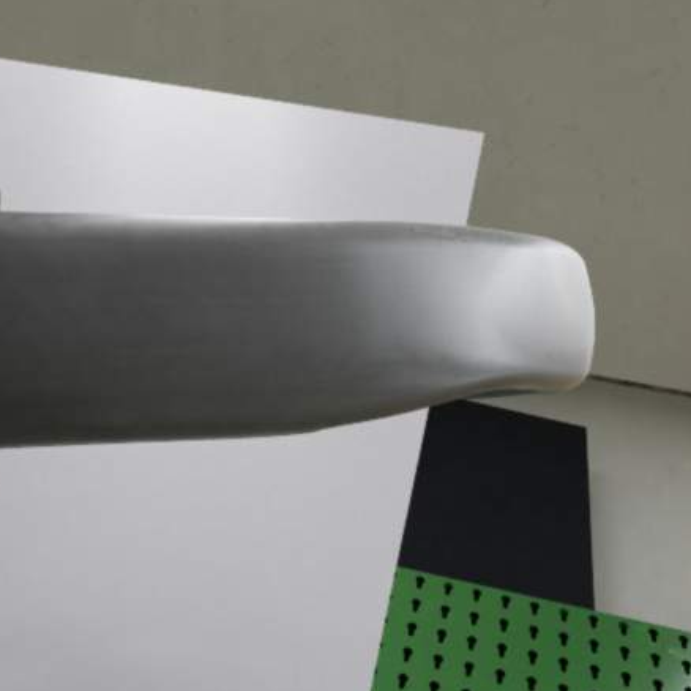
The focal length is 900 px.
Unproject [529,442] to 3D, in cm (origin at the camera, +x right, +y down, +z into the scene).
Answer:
(41.5, 21.8, 206.0)

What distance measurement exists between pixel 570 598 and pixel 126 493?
4.453 feet

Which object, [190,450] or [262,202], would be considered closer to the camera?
[190,450]

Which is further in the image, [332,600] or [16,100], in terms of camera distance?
[16,100]

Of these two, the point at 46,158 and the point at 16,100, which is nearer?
the point at 46,158

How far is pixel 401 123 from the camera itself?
39.32 inches

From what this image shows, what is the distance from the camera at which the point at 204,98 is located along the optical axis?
101.4 cm

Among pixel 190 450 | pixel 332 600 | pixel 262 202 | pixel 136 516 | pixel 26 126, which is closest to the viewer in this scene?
pixel 332 600

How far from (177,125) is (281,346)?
85.8 centimetres

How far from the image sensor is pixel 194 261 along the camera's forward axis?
13.9 centimetres

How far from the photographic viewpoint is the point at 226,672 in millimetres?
447

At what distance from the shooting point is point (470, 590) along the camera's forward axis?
159.5 centimetres

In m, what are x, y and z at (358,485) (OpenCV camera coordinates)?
(0.008, 0.085, 0.558)

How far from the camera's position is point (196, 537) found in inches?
20.25

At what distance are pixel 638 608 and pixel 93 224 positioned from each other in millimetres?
1910

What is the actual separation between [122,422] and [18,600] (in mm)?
380

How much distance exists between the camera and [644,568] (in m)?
1.939

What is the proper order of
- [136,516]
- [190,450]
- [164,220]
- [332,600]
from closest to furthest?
[164,220]
[332,600]
[136,516]
[190,450]

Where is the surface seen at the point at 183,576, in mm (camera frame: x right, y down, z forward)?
(-88, 125, 492)

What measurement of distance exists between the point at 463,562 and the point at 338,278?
168.4cm

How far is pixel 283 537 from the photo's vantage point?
52.0cm

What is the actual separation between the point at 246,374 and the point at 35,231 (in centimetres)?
3.9

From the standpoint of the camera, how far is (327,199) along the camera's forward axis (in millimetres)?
849
